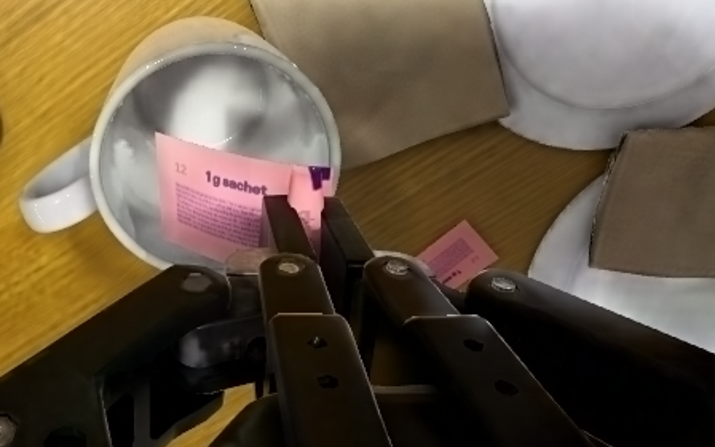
The brown napkin @ <655, 178> is at a depth of 0.408 meters.
The camera sees pixel <122, 430> at a depth of 0.102 meters.
Pixel <96, 254> is more remote from the camera than pixel <399, 444> by 0.255 meters.
From where the picture was taken, pixel <388, 74> is about 0.348 meters away.
The vector from pixel <181, 209> to the brown napkin @ <655, 178> has a length of 0.305 meters.
Pixel <181, 209> appears at a camera distance of 0.184 meters.
Pixel <32, 387> sits 0.082 meters from the camera.
